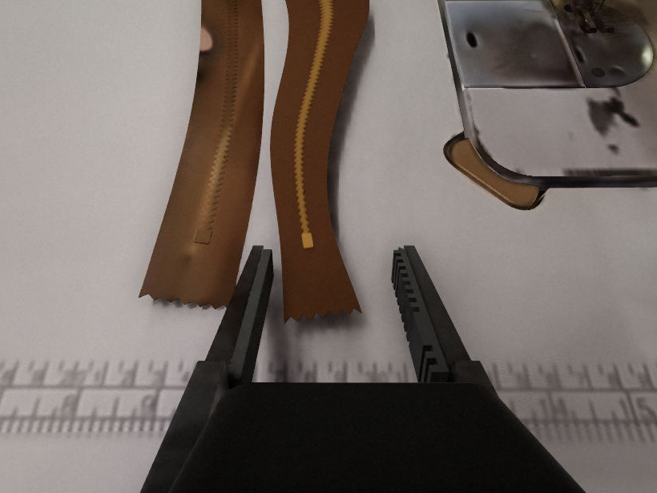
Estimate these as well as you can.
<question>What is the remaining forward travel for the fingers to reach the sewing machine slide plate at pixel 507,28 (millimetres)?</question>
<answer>about 110 mm</answer>
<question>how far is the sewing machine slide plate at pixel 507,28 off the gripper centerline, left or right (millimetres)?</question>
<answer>92 mm to the right</answer>
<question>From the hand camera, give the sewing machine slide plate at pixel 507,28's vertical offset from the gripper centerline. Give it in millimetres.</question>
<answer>73 mm up</answer>
